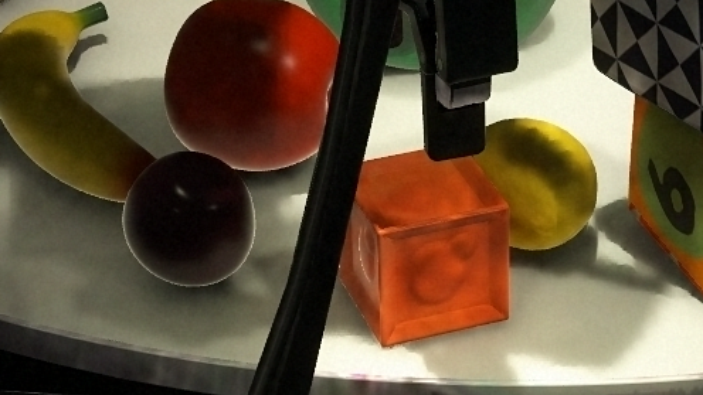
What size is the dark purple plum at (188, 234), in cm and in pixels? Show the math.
Real span ≈ 5.4 cm
Opposite edges: (188, 151), (188, 285)
Apparent span = 285 - 151 = 134 px
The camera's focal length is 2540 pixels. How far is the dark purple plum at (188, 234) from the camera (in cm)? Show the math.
Distance = focal length · real span / apparent span = 2540 · 5.4 / 134 = 102.4 cm
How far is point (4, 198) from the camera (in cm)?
109.1
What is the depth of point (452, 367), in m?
0.98
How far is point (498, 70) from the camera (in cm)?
88.5
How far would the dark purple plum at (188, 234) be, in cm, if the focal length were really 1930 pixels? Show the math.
Distance = focal length · real span / apparent span = 1930 · 5.4 / 134 = 77.8 cm
